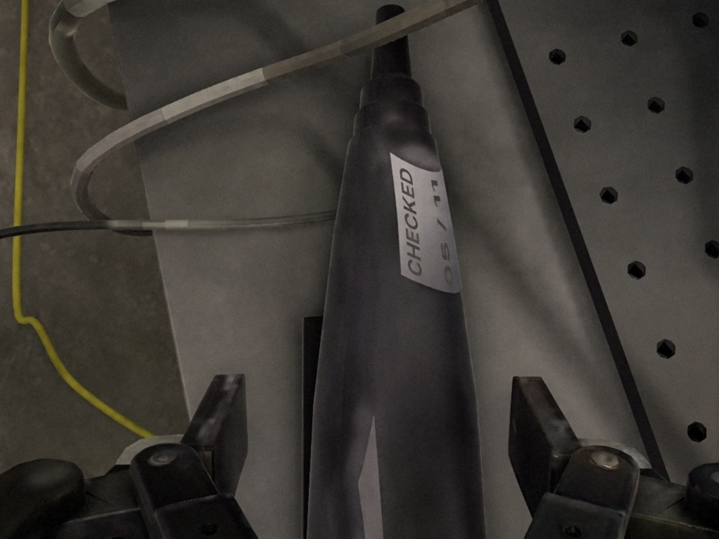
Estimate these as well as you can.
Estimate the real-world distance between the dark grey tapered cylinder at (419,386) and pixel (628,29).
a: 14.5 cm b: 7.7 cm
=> a
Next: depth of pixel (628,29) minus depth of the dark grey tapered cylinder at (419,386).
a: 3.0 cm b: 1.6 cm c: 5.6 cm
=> c
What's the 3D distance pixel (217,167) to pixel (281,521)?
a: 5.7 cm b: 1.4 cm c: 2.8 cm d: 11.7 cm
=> d
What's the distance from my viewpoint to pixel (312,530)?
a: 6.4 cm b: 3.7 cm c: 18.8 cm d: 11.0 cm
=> c
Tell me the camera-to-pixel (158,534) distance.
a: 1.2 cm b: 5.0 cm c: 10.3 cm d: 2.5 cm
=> c
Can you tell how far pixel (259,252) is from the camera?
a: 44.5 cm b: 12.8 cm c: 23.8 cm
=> c
